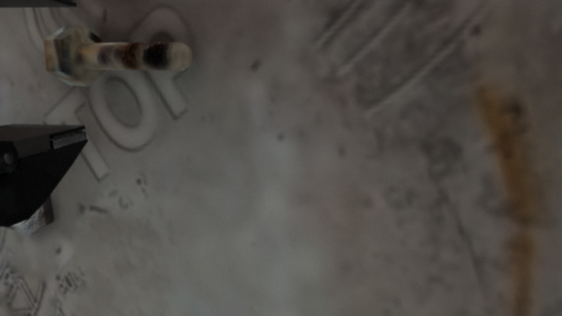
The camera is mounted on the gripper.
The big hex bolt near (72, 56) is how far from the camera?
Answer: 5.9 inches
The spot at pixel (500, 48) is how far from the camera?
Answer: 3.8 inches
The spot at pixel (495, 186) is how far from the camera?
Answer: 4.0 inches
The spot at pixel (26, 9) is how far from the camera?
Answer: 7.1 inches
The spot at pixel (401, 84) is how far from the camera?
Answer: 4.3 inches
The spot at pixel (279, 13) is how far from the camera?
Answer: 4.9 inches
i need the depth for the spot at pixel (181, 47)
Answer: 5.4 inches
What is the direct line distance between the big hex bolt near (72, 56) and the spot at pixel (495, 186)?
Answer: 5.2 inches
